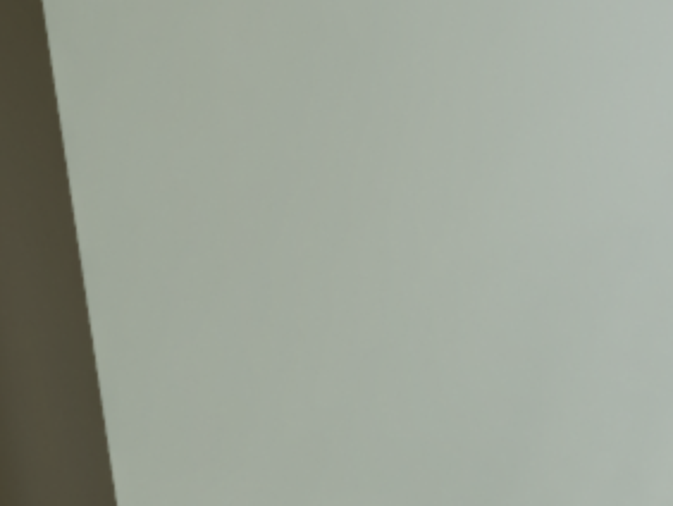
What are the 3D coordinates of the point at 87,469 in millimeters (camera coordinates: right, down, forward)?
(-11, 9, 59)

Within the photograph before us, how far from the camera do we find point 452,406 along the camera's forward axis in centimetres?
10.2

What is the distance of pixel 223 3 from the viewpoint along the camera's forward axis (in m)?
0.064

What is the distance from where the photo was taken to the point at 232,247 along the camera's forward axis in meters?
0.067

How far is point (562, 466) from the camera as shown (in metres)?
0.140

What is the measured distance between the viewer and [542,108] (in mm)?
120

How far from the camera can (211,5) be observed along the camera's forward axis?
0.063 meters

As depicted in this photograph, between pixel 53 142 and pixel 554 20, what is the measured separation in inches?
3.01

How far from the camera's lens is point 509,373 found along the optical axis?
0.117 m

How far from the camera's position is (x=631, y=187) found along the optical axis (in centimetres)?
16.7

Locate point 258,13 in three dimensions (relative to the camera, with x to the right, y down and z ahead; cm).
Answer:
(-0.4, -1.2, 6.7)

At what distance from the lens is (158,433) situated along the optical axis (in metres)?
0.062

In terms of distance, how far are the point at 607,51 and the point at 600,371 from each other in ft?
0.123

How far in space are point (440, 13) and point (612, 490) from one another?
0.315 ft

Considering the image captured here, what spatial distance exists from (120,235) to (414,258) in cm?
3.6

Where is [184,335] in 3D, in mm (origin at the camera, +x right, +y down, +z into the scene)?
(-7, 4, 63)
